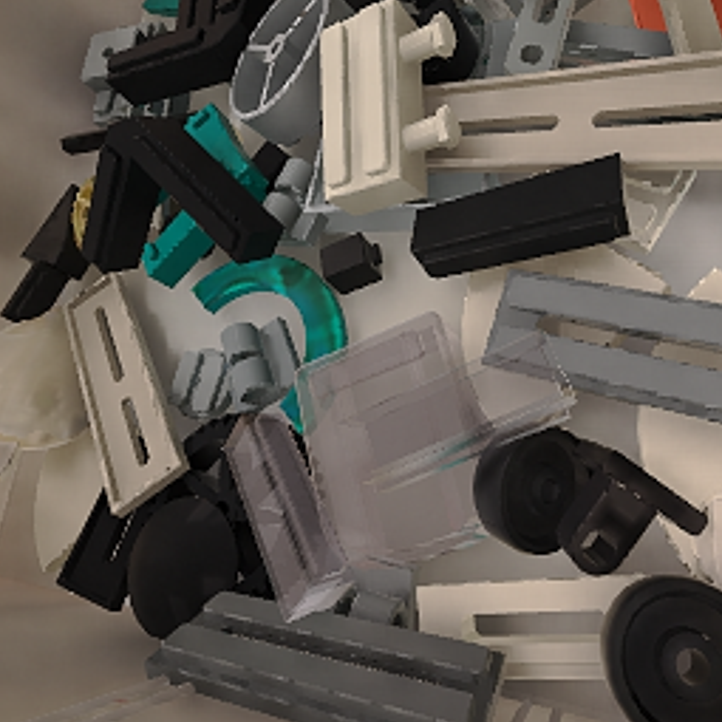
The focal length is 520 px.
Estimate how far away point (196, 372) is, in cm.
11.4
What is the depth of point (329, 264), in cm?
10.3
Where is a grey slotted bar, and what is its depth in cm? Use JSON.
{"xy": [695, 389], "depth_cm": 6.7}
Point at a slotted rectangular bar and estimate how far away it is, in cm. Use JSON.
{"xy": [669, 89], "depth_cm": 7.6}
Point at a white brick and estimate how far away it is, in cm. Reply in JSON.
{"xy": [358, 52], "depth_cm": 8.9}
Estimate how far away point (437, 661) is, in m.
0.07
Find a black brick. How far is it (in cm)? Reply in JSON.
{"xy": [454, 244], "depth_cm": 8.3}
